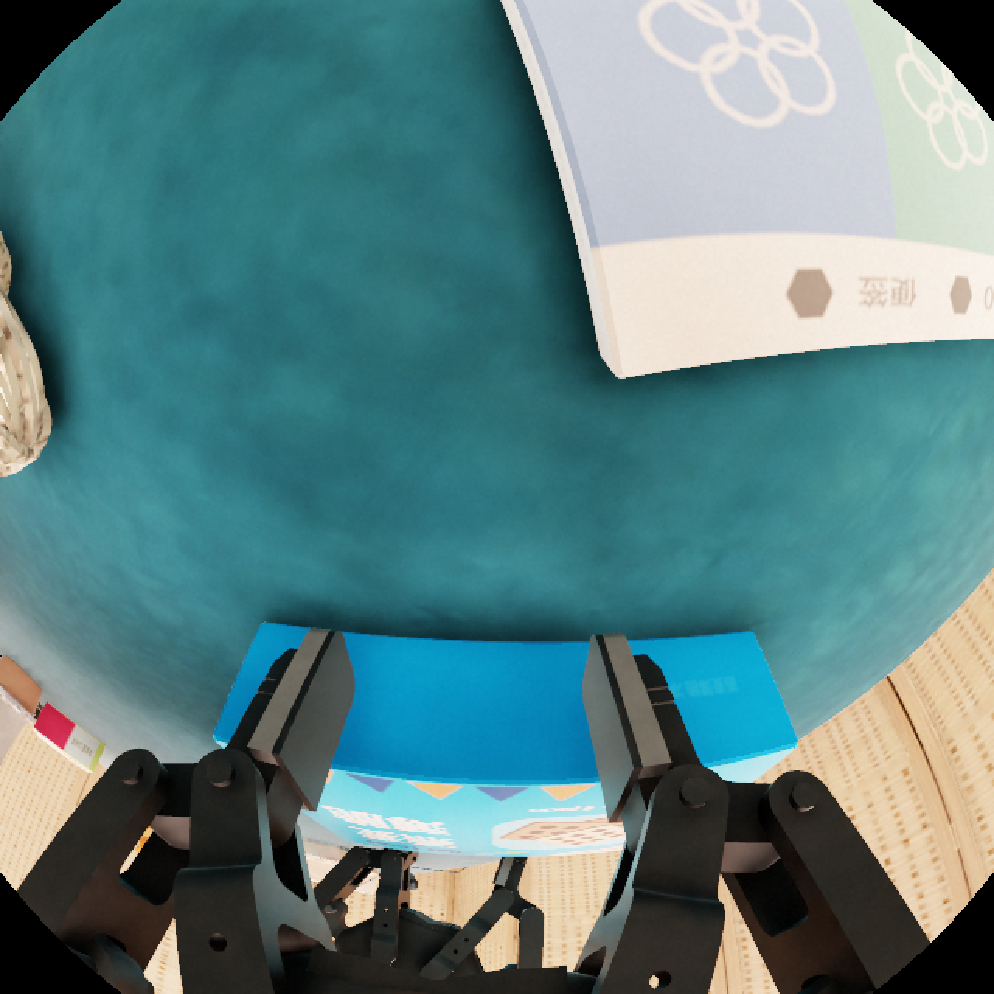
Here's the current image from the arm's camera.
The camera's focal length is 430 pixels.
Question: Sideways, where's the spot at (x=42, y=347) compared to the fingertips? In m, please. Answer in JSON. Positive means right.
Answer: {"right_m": -0.12}

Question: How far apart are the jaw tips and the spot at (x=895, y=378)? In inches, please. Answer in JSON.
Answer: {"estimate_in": 5}

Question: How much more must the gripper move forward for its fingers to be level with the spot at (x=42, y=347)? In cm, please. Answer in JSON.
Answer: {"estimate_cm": 1}

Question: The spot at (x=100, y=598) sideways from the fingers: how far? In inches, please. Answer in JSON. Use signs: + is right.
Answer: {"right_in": -7}

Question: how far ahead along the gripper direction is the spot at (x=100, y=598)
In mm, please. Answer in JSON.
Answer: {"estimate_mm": 32}

